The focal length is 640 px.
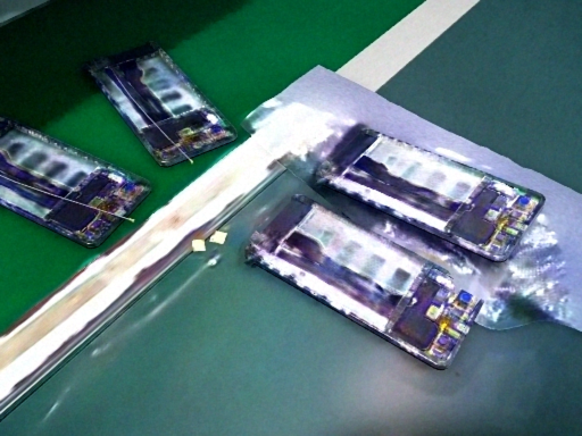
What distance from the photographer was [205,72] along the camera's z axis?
61.5 centimetres

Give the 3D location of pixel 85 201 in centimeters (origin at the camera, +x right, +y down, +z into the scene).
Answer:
(-15.6, -1.3, 48.5)

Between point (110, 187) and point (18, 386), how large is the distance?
0.169 metres

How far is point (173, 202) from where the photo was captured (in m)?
0.494

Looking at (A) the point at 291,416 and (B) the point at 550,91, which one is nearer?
(A) the point at 291,416

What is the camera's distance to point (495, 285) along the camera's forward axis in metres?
0.451

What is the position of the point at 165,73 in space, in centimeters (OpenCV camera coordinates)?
(-11.9, -13.7, 60.3)

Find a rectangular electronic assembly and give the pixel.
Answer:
[423, 328]

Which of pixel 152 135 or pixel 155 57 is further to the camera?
pixel 155 57

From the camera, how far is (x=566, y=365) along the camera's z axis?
0.425 metres

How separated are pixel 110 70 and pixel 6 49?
0.370ft

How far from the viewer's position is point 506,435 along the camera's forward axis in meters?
0.389

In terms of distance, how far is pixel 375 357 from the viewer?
419 mm

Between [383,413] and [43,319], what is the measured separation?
22.8 cm

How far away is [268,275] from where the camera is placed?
0.457 metres

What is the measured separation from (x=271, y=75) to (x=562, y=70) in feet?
0.988

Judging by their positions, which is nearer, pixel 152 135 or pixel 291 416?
pixel 291 416

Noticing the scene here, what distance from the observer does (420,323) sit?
430 millimetres
